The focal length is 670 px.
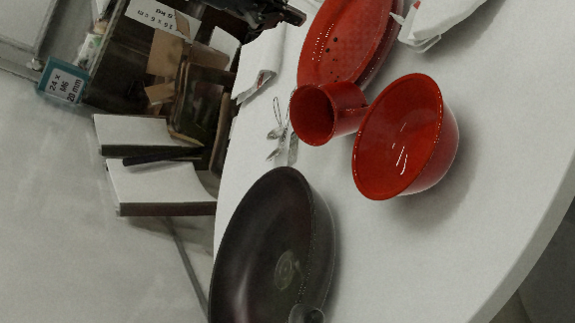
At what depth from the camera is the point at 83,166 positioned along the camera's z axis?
7.478 ft

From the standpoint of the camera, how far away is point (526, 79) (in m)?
0.737

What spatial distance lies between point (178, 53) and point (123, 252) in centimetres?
99.6

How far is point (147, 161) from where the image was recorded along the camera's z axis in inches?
90.23

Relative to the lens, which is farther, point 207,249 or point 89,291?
point 207,249

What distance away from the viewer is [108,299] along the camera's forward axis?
1.526 meters

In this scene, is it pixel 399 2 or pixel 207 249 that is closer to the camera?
pixel 399 2

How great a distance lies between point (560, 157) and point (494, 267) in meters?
0.130

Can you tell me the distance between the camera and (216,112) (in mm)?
2538

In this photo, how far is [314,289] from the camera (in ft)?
2.966

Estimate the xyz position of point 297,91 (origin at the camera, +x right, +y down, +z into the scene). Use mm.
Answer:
(15, -102, 968)

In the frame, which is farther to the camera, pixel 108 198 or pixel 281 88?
pixel 108 198

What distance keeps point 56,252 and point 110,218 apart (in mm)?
351

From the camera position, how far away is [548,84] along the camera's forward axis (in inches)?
27.80

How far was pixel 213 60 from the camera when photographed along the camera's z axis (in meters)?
2.580

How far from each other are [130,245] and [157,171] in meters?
0.495

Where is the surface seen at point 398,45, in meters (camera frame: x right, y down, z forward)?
(0.165, -0.172, 0.989)
